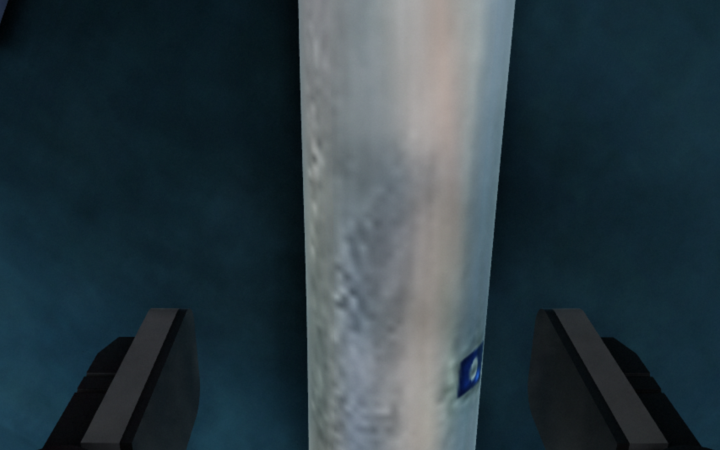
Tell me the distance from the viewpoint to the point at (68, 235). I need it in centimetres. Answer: ~15.8 cm
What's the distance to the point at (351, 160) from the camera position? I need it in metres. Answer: ~0.115 m
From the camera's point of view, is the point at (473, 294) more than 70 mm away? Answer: yes
